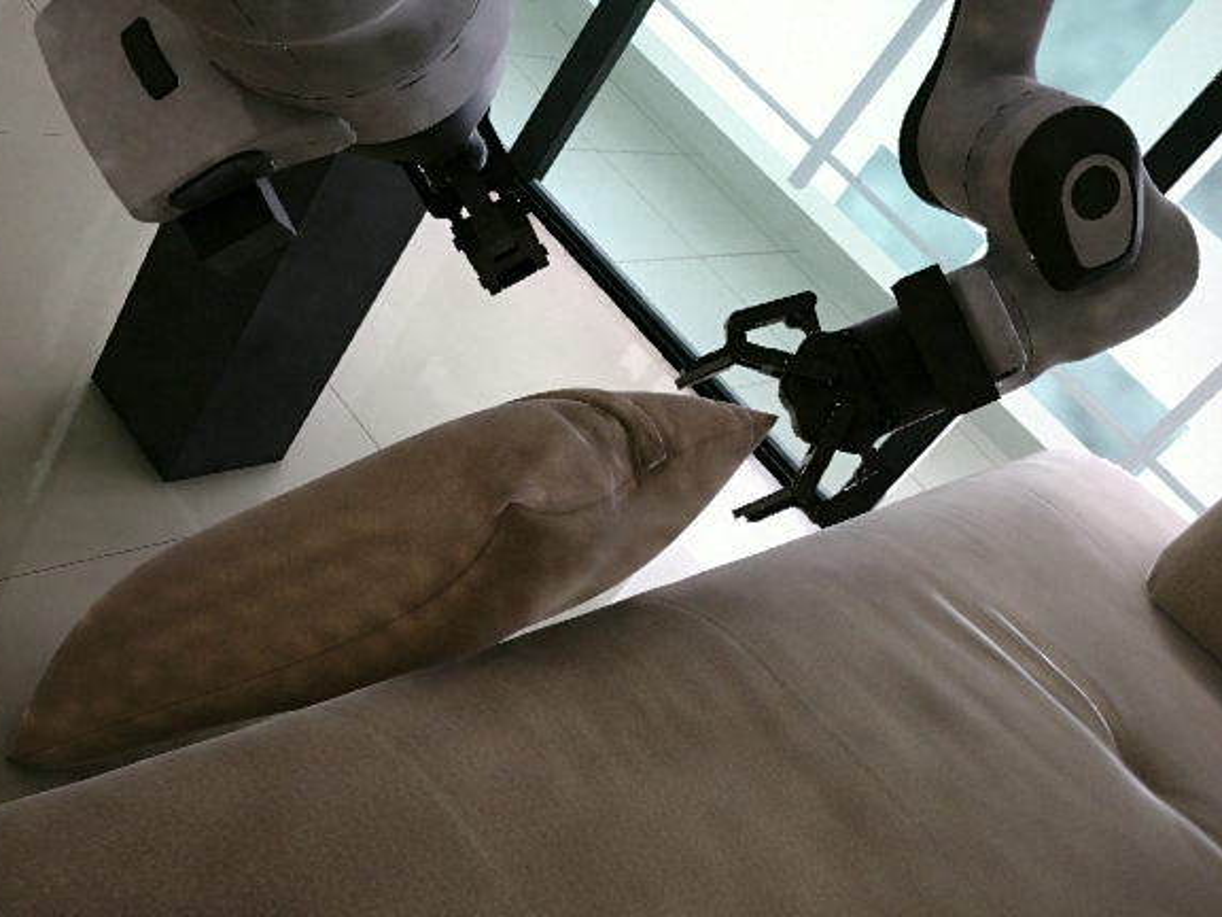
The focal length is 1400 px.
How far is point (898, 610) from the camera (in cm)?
100.6
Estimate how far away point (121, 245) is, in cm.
151.0
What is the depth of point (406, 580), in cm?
73.5
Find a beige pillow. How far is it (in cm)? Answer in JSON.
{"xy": [522, 550], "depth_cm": 69.9}
